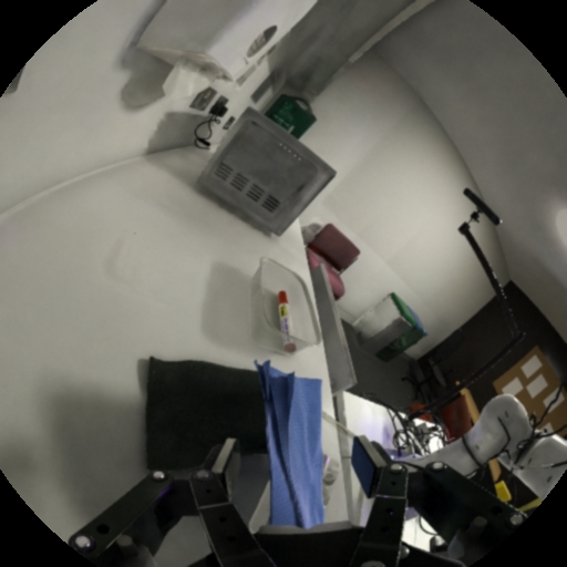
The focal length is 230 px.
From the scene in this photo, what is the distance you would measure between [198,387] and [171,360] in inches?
1.84

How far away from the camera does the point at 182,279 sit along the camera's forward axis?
0.32m

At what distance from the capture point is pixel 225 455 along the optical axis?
0.09 metres

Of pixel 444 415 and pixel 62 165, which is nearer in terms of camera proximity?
pixel 62 165

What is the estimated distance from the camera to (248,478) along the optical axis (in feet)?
0.58

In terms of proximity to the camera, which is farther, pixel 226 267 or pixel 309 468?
pixel 226 267

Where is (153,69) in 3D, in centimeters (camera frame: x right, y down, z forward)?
(-23.3, -38.3, 24.3)

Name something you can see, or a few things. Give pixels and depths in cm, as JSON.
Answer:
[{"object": "microwave", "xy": [268, 162], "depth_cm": 51.7}, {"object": "blue towel", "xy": [300, 473], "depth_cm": 14.7}, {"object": "paper towel", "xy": [182, 74], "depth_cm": 25.4}, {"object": "marker", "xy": [284, 317], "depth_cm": 39.8}, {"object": "clear container", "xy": [260, 330], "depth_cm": 31.6}]

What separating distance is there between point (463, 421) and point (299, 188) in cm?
196.1

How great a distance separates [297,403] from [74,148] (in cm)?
46.8

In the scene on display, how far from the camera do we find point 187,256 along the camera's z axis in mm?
361

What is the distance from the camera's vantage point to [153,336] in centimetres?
22.9

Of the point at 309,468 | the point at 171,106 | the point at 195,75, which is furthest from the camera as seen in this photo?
the point at 171,106

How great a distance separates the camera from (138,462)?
0.13 metres

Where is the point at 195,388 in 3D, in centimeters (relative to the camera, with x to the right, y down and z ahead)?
(-8.7, 10.4, 20.4)

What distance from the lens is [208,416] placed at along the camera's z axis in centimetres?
17.4

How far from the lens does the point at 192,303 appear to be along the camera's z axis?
0.992 ft

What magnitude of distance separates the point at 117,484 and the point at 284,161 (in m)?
0.63
